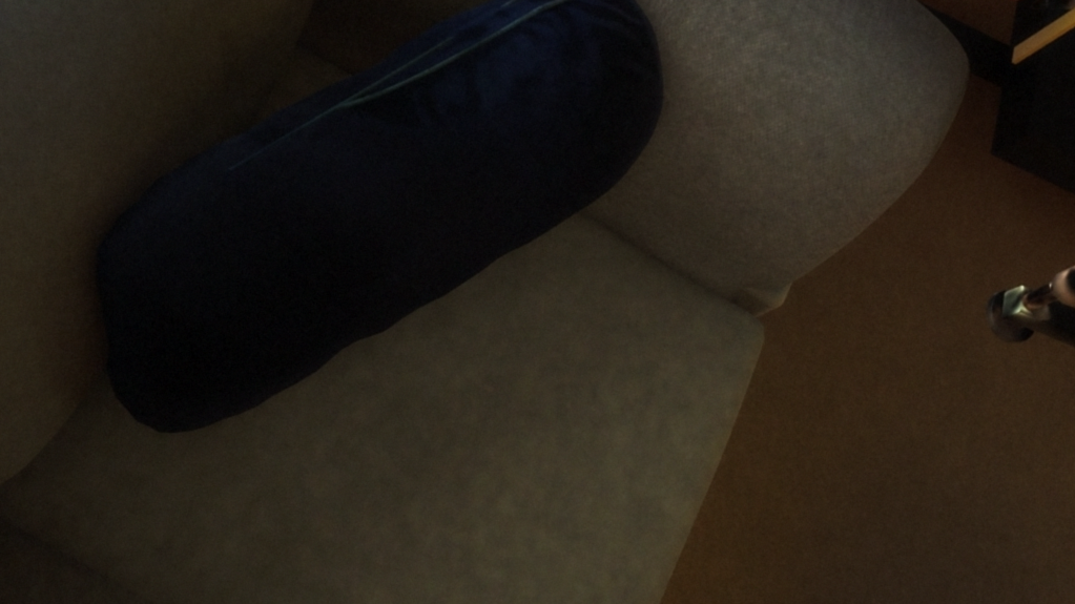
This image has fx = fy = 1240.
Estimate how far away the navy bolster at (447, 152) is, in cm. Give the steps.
True span ≈ 51.0 cm
Edges: (108, 348), (655, 33)
Span in pixels = √((655 - 108)² + (348 - 33)²) = 631 px
Depth = focal length × true span / span in pixels = 1240 × 51.0 / 631 = 100.2 cm
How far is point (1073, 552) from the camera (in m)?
1.861
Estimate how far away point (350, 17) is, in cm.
121.9
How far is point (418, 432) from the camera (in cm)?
116.6
